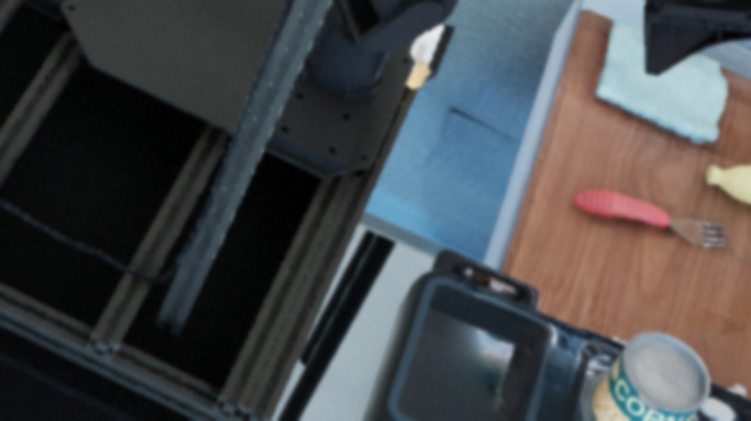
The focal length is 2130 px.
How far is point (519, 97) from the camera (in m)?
2.024
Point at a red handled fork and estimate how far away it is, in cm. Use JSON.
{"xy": [633, 210], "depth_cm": 172.5}
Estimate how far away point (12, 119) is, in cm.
160.4
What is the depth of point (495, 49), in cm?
199.8
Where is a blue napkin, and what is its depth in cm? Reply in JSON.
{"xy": [689, 96], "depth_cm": 185.2}
